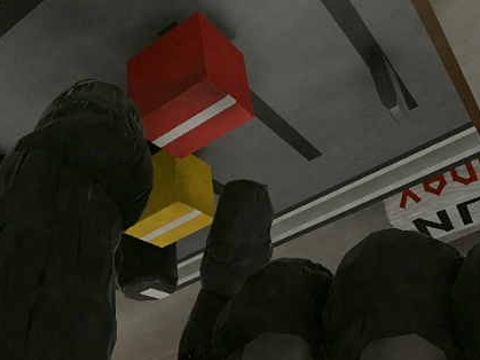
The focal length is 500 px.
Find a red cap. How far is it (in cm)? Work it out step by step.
Pixel: (191, 80)
Endpoints: (160, 37), (217, 137)
Apparent size = sqrt((217 - 160)**2 + (137 - 37)**2) = 115 px
Real size ~ 2.7 cm
Distance = focal length * real size / apparent size = 500 * 2.7 / 115 = 11.7 cm
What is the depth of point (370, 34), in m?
0.140
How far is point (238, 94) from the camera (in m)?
0.118
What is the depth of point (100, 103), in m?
0.084
